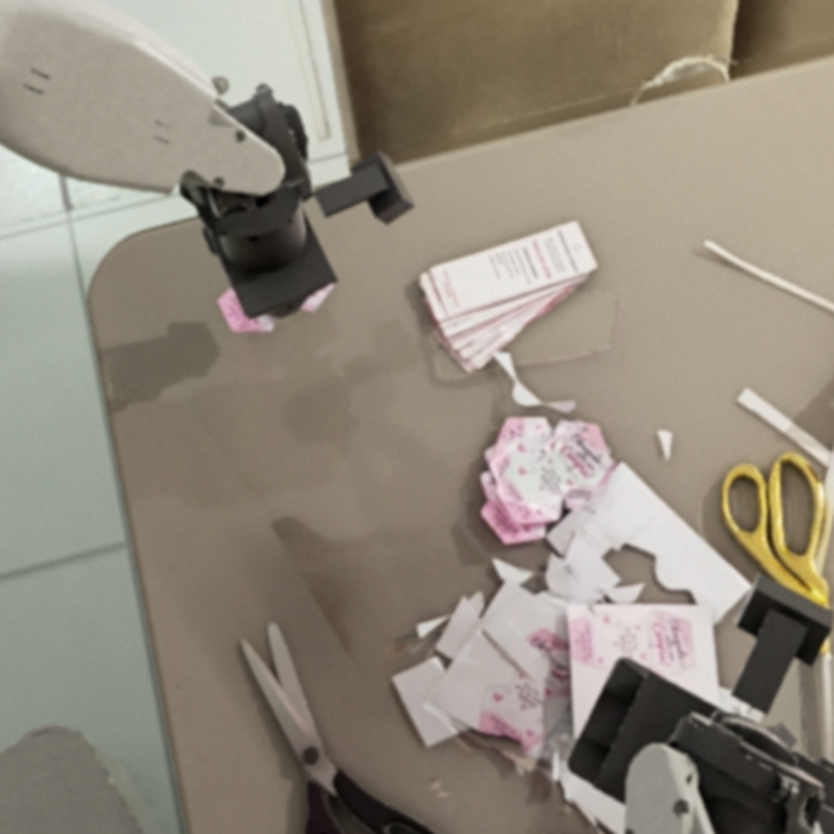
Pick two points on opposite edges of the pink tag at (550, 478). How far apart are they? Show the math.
Actual span ≈ 8.3 cm
Edges: (508, 510), (599, 443)
Span in pixels = sqrt((599 - 508)^2 + (510 - 443)^2) = 113 px
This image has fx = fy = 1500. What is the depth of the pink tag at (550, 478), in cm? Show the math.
Distance = focal length * actual span / span in pixels = 1500 * 8.3 / 113 = 110.2 cm
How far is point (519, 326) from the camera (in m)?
1.144
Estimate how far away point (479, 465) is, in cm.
109.7
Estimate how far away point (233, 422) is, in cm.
111.8
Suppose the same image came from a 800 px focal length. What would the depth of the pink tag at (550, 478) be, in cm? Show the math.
Distance = focal length * actual span / span in pixels = 800 * 8.3 / 113 = 58.8 cm
